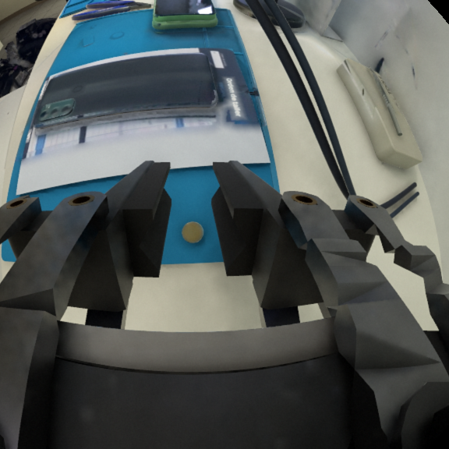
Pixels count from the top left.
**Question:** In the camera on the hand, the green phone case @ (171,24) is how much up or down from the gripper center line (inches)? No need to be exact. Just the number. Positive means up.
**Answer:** +6

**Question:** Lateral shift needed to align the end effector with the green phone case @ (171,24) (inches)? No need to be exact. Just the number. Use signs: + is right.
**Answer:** -1

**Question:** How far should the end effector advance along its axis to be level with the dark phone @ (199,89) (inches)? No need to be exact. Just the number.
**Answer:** 4

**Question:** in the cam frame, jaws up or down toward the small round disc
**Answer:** down

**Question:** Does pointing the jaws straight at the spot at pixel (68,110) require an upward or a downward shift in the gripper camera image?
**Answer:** up

